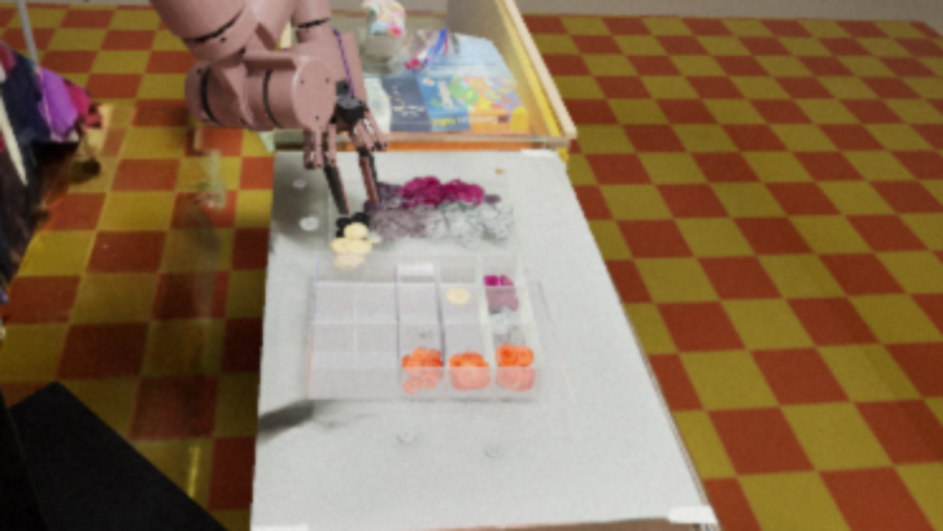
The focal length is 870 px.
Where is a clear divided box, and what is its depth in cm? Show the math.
Position in the image: (347, 340)
Endpoints: (311, 326), (535, 326)
Apparent span = 535 − 311 = 224 px
True span ≈ 23.3 cm
Depth = focal length × true span / apparent span = 870 × 23.3 / 224 = 90.5 cm
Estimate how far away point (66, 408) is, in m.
1.707
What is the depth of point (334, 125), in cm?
99.9
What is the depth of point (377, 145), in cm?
103.7
